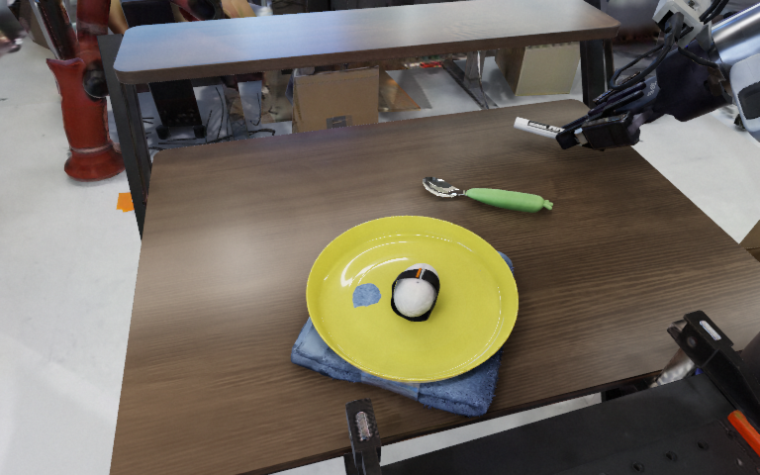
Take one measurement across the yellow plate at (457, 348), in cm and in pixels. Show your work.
Physical size ≈ 18.4 cm
Edges: (306, 299), (518, 299)
Size in the image = 518 − 306 = 212 px
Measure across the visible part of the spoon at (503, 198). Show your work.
Physical size ≈ 14.9 cm
Edges: (422, 184), (552, 207)
Size in the image = √((552 − 422)² + (207 − 184)²) = 132 px
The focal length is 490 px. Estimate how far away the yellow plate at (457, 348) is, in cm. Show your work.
Depth = focal length × physical size / size in the image = 490 × 18.4 / 212 = 42.5 cm
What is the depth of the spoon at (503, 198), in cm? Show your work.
Depth = focal length × physical size / size in the image = 490 × 14.9 / 132 = 55.3 cm
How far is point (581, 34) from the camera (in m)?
0.632
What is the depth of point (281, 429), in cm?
38.0
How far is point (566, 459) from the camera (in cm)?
33.3
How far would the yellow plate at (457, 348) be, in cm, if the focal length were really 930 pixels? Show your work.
Depth = focal length × physical size / size in the image = 930 × 18.4 / 212 = 80.7 cm
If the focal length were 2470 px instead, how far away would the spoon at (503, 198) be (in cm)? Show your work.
Depth = focal length × physical size / size in the image = 2470 × 14.9 / 132 = 278.8 cm
